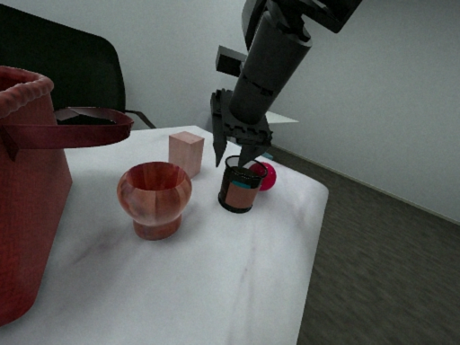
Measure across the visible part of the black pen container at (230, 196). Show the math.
Actual span ~ 7.9 cm
Opposite edges: (221, 181), (259, 188)
Apparent span = sqrt((259 - 221)**2 + (188 - 181)**2) = 39 px
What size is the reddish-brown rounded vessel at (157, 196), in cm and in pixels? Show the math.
Actual span ~ 12.1 cm
Opposite edges: (141, 163), (175, 232)
Apparent span = sqrt((175 - 141)**2 + (232 - 163)**2) = 77 px
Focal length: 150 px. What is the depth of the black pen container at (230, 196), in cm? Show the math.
Depth = focal length * actual span / apparent span = 150 * 7.9 / 39 = 30.4 cm
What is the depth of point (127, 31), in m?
0.912
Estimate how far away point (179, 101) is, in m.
1.415
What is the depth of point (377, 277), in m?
1.093
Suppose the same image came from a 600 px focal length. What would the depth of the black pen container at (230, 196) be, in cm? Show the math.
Depth = focal length * actual span / apparent span = 600 * 7.9 / 39 = 121.5 cm
